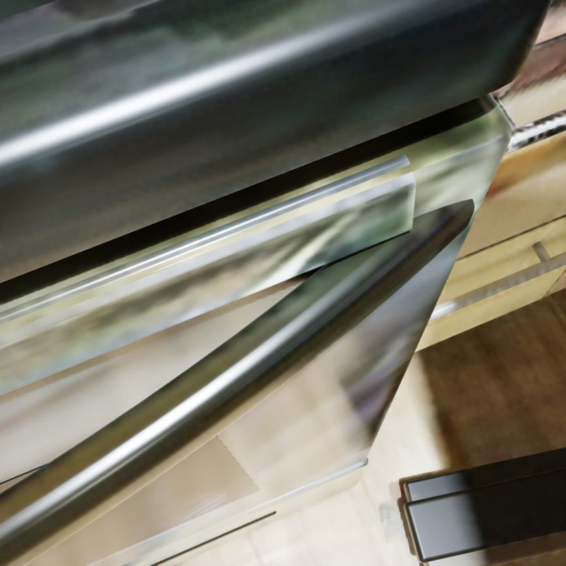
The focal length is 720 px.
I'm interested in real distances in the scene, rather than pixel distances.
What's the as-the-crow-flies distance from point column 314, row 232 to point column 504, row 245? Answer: roughly 20.8 inches
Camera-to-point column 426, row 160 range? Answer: roughly 7.1 inches
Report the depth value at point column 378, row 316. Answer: roughly 11.0 inches
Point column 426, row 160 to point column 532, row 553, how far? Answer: roughly 32.3 inches
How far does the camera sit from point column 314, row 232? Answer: roughly 7.1 inches
